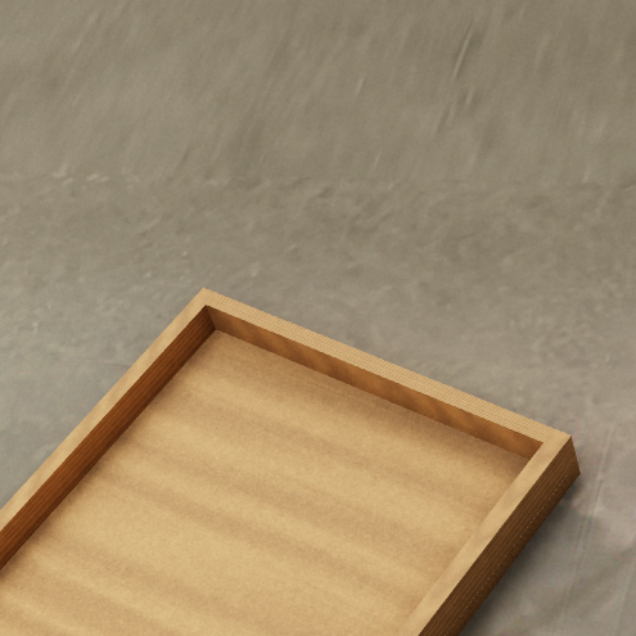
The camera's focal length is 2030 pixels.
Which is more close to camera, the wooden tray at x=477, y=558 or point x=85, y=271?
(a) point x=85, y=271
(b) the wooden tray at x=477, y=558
b
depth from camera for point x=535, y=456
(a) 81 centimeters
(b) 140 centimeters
a
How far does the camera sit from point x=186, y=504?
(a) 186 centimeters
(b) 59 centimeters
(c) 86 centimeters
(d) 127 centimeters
c
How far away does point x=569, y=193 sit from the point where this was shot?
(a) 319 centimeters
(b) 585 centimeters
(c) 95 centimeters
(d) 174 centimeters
c
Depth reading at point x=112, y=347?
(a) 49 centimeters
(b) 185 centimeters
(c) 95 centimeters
c
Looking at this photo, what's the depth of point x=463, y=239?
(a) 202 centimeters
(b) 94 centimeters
b
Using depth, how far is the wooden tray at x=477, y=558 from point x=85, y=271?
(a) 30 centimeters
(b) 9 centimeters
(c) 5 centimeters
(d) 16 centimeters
a
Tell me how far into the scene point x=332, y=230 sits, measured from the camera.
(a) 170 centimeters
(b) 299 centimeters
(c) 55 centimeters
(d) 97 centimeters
d
